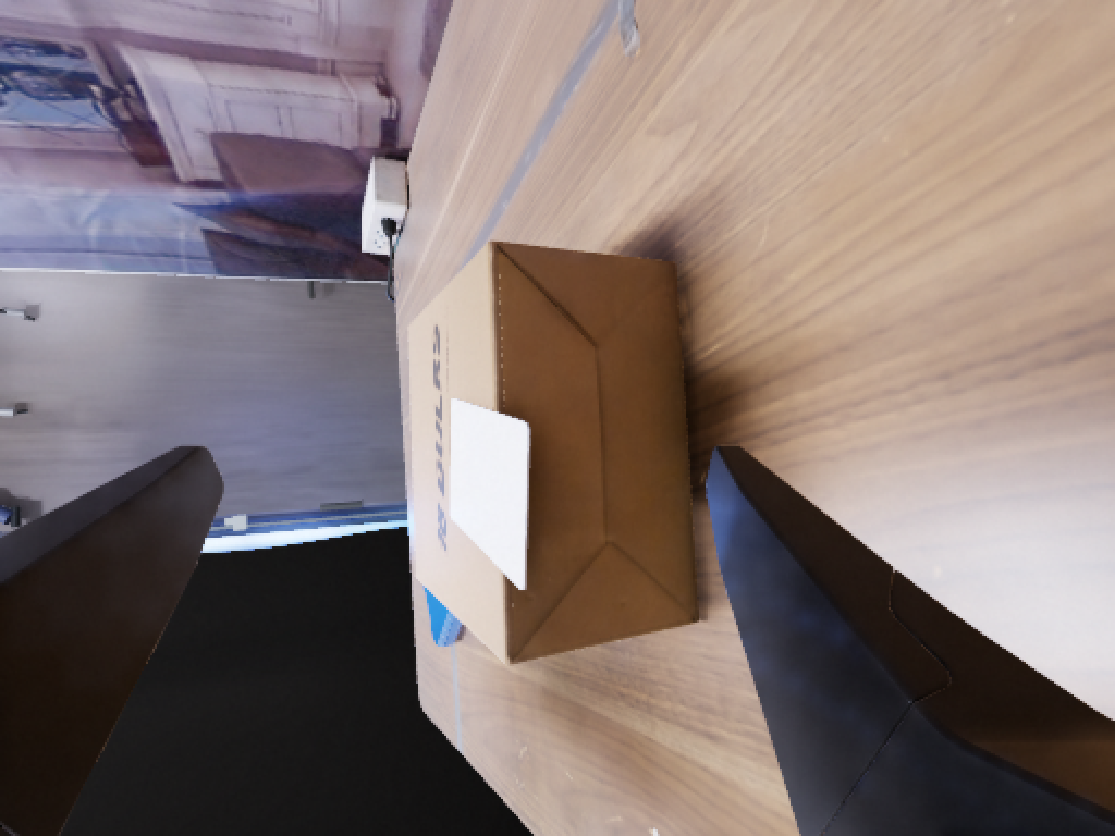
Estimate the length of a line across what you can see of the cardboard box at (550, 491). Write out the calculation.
Physical size ~ 15.1 cm
Edges: (535, 246), (561, 652)
Size in the image = sqrt((561 - 535)**2 + (652 - 246)**2) = 407 px
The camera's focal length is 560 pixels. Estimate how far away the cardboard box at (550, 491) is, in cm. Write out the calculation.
Depth = focal length * physical size / size in the image = 560 * 15.1 / 407 = 20.8 cm
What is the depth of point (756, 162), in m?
0.20
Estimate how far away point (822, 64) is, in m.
0.18
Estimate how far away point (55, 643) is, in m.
0.07
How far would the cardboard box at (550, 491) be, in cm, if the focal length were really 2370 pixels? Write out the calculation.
Depth = focal length * physical size / size in the image = 2370 * 15.1 / 407 = 87.9 cm
